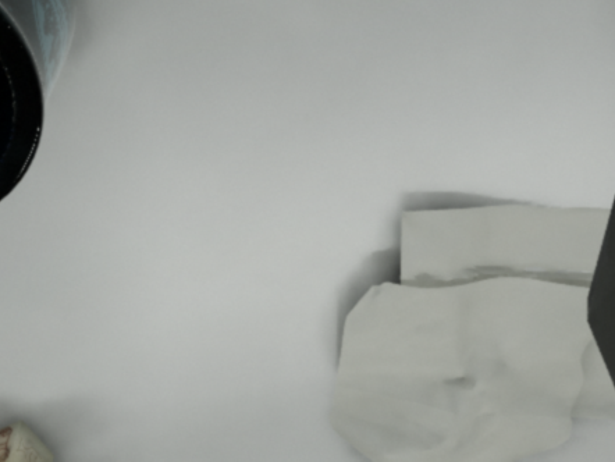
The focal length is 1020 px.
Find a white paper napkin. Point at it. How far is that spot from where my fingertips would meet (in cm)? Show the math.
Where the fingertips would meet: at (256, 182), depth ≈ 13.5 cm
White paper napkin: at (480, 401), depth ≈ 48.9 cm
Forward = object depth - fingertip depth = 48.9 - 13.5 = 35.4 cm
Right of the fingertips ≈ 11.5 cm
Down from the fingertips ≈ 12.4 cm
Straight-line distance = √(forward² + right² + down²) = √(35.4² + 11.5² + 12.4²) = 39.2 cm
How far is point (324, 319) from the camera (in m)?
0.485
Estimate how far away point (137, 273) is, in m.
0.477
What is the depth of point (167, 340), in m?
0.495
